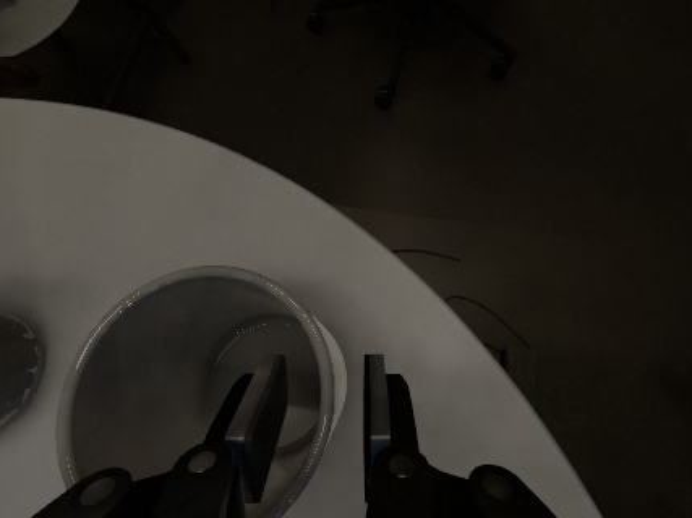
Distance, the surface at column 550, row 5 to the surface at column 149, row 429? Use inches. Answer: Close to 67.5 in.
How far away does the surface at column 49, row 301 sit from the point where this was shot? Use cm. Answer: That's 21.7 cm.
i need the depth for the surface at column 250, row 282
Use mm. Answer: Around 114 mm.
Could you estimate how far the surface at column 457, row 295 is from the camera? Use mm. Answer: 940 mm from the camera.
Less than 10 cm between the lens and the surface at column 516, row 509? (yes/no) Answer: yes
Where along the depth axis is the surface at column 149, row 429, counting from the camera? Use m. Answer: It's 0.138 m away.
